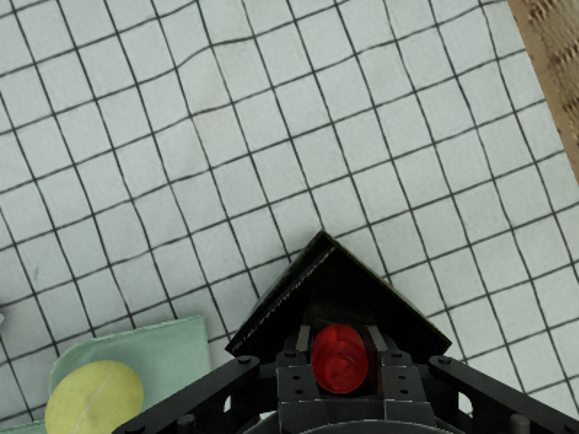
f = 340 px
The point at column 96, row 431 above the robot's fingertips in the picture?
No.
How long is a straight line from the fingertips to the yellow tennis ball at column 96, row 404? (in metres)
Around 0.189m to the yellow tennis ball at column 96, row 404.
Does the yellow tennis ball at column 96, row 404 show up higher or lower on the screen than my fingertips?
In the photo, the yellow tennis ball at column 96, row 404 appears lower than the fingertips.
